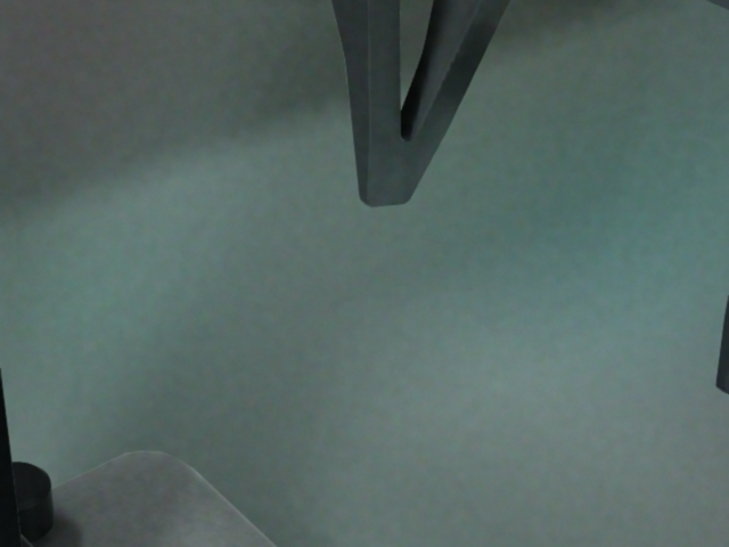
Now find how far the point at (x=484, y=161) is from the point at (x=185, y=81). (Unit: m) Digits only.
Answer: 0.26
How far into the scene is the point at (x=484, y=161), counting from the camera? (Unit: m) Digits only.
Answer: 2.10
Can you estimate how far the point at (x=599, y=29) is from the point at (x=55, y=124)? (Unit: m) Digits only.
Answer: 0.45
